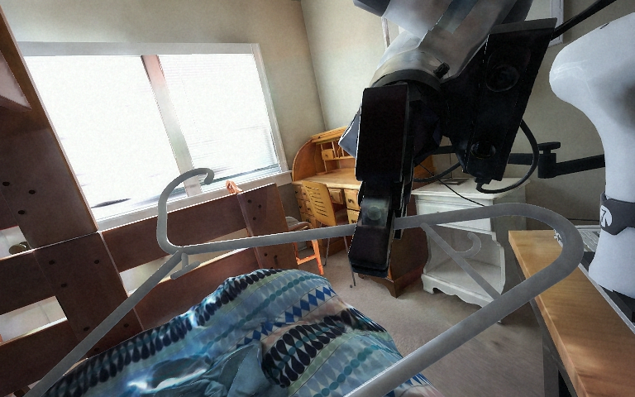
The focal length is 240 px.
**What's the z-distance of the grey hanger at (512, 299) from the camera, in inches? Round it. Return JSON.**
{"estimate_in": 4}

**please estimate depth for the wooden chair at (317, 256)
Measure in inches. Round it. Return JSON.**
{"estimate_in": 80}

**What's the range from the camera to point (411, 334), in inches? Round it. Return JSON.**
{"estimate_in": 52}

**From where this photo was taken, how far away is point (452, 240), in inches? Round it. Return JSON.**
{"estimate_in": 67}

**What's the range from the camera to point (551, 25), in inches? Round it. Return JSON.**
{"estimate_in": 6}

